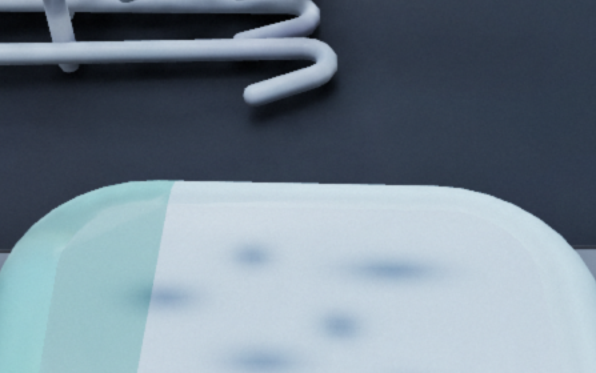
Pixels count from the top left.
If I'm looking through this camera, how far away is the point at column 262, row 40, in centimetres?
about 17.0 centimetres
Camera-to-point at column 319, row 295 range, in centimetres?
about 9.7 centimetres
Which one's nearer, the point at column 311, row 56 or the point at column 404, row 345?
the point at column 404, row 345
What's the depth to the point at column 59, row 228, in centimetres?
about 10.4 centimetres
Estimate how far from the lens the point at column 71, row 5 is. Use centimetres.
about 17.9 centimetres
